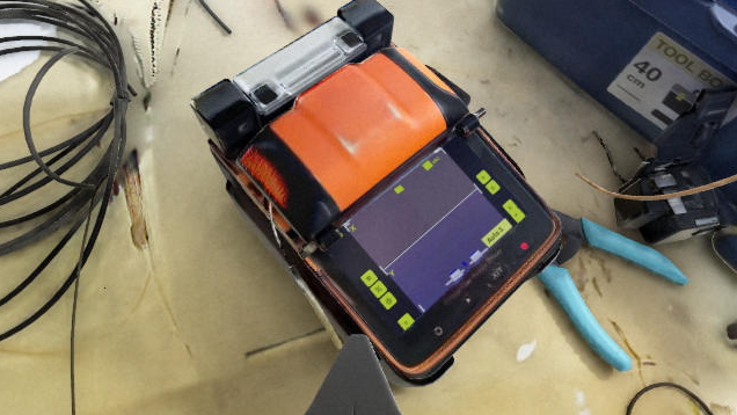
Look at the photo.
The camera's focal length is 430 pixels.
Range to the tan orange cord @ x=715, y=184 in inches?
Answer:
Approx. 9.4 inches
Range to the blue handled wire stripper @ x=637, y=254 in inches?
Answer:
Approx. 12.5 inches
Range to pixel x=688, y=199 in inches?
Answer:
Approx. 12.0 inches
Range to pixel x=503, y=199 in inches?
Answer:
Approx. 10.0 inches
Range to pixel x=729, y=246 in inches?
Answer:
Approx. 12.3 inches
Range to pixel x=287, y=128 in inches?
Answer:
Approx. 8.6 inches
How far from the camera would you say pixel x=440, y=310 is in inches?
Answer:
Approx. 9.1 inches
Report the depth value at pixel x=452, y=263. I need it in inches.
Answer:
Approx. 9.4 inches
